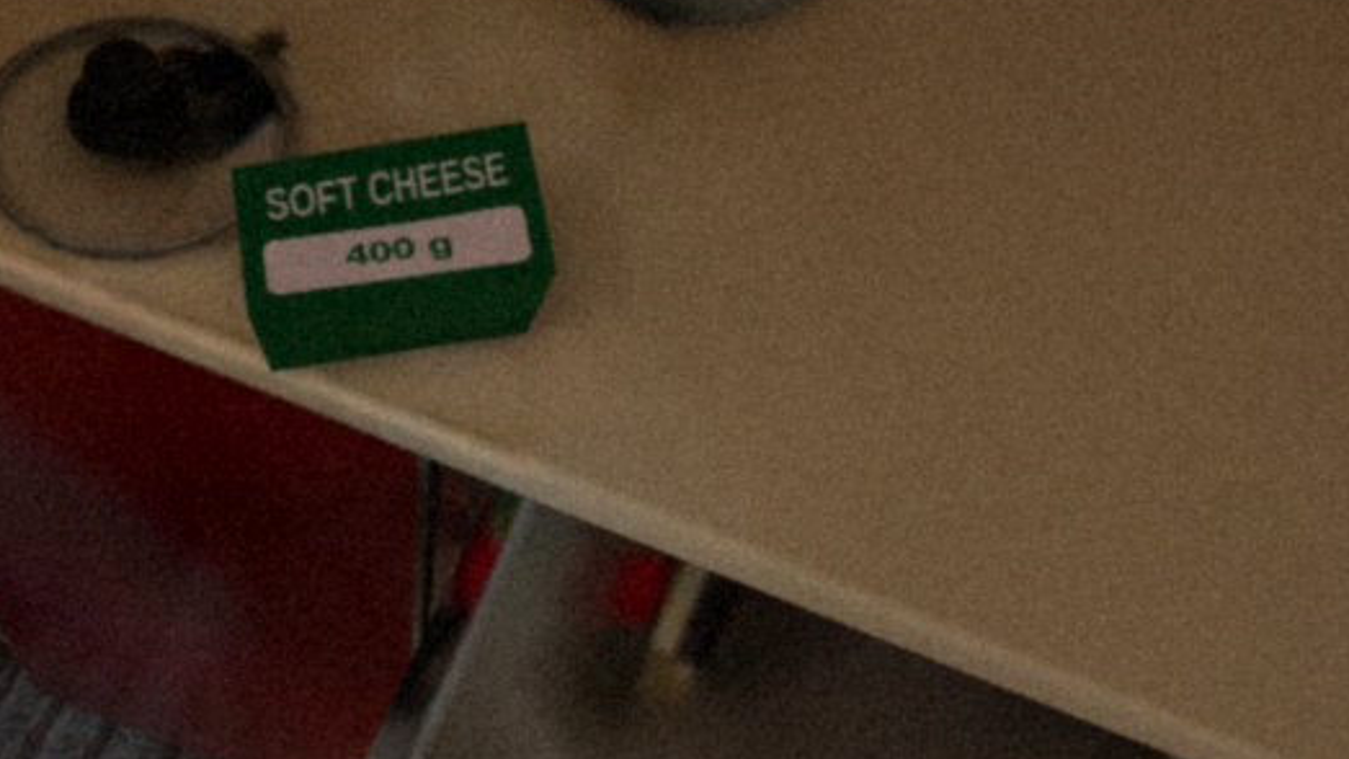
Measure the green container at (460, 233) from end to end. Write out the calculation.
Physical size ≈ 14.3 cm
Opposite edges: (242, 271), (546, 223)
Size in the image = sqrt((546 - 242)^2 + (271 - 223)^2) = 308 px
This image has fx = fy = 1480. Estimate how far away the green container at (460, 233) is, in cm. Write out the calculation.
Distance = focal length * physical size / size in the image = 1480 * 14.3 / 308 = 68.7 cm
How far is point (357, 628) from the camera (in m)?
1.01
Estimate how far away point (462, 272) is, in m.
0.68
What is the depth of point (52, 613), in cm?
120.3
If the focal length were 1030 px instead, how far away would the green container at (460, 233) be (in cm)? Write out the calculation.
Distance = focal length * physical size / size in the image = 1030 * 14.3 / 308 = 47.8 cm
